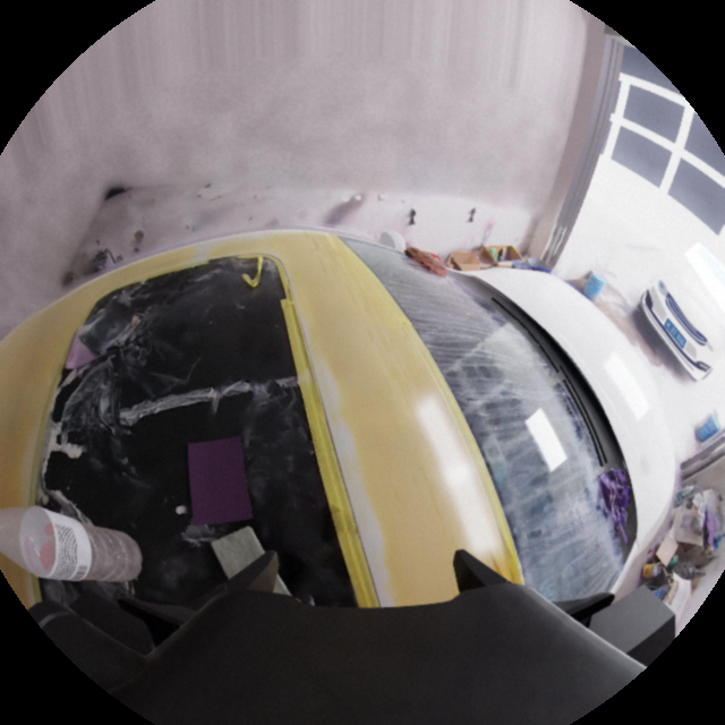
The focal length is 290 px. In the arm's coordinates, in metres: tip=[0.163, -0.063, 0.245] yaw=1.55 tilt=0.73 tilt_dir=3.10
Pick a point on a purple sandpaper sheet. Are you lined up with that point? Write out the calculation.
Purple sandpaper sheet: pixel (222, 503)
Where the gripper would land if lowered vertically: (360, 556)
Offset right in the picture ≈ -0.162 m
Offset up in the picture ≈ 0.048 m
Picture right, in the arm's axes = (cos(yaw), sin(yaw)) = (cos(1.55), sin(1.55)) = (0.021, 1.000)
Picture up, in the arm's axes = (-sin(yaw), cos(yaw)) = (-1.000, 0.021)
Move = offset right × picture right + offset up × picture up = -0.162 × (0.021, 1.000) + 0.048 × (-1.000, 0.021) = (-0.051, -0.161) m
Goal = tip + move = (0.163, -0.063) + (-0.051, -0.161) = (0.112, -0.224) m
Length of the move = √((-0.051)² + (-0.161)²) = 0.169 m
Lined up (within 0.02 m)? 0.169 ≥ 0.02, so no
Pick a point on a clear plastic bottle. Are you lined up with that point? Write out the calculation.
Clear plastic bottle: pixel (121, 562)
Where the gripper would land if lowered vertically: (360, 556)
Offset right in the picture ≈ -0.252 m
Offset up in the picture ≈ -0.054 m
Picture right, in the arm's axes = (cos(yaw), sin(yaw)) = (cos(1.55), sin(1.55)) = (0.021, 1.000)
Picture up, in the arm's axes = (-sin(yaw), cos(yaw)) = (-1.000, 0.021)
Move = offset right × picture right + offset up × picture up = -0.252 × (0.021, 1.000) + (-0.054) × (-1.000, 0.021) = (0.049, -0.253) m
Goal = tip + move = (0.163, -0.063) + (0.049, -0.253) = (0.212, -0.316) m
Length of the move = √(0.049² + (-0.253)²) = 0.258 m
Lined up (within 0.02 m)? 0.258 ≥ 0.02, so no
